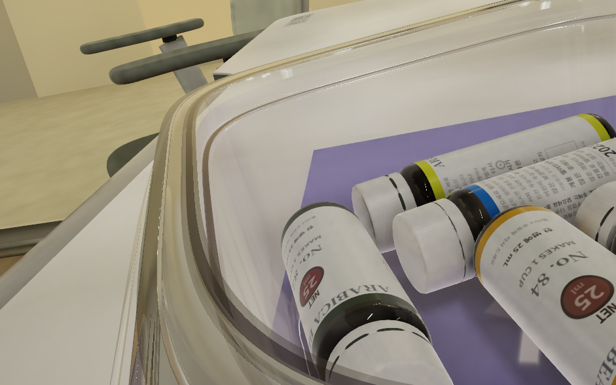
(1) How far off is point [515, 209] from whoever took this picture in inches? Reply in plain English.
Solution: In this image, the depth of point [515, 209] is roughly 5.8 inches.
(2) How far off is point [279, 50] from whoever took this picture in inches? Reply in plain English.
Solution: In this image, the depth of point [279, 50] is roughly 25.0 inches.
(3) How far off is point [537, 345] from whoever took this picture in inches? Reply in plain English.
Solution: In this image, the depth of point [537, 345] is roughly 5.0 inches.
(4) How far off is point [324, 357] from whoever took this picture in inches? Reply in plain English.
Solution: In this image, the depth of point [324, 357] is roughly 4.9 inches.
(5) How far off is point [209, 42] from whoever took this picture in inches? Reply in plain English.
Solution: In this image, the depth of point [209, 42] is roughly 46.0 inches.
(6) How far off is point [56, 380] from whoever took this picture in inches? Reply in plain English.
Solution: In this image, the depth of point [56, 380] is roughly 7.0 inches.
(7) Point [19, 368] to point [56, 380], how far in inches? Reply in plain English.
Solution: The real-world distance between point [19, 368] and point [56, 380] is approximately 0.7 inches.
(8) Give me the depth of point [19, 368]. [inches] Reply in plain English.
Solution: From the viewpoint of this photo, point [19, 368] is 7.4 inches away.
